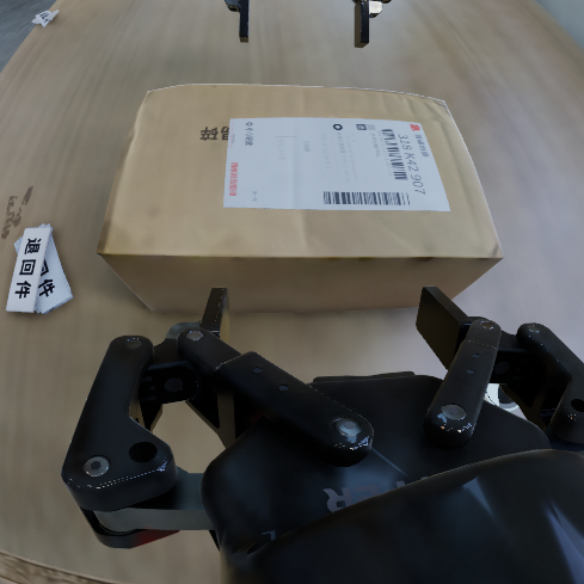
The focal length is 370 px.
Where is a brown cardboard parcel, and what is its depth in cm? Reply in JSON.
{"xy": [320, 227], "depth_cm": 19.6}
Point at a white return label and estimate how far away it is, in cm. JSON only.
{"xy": [34, 252], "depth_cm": 27.8}
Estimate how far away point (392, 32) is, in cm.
48.8
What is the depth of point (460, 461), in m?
0.062
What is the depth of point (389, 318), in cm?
27.7
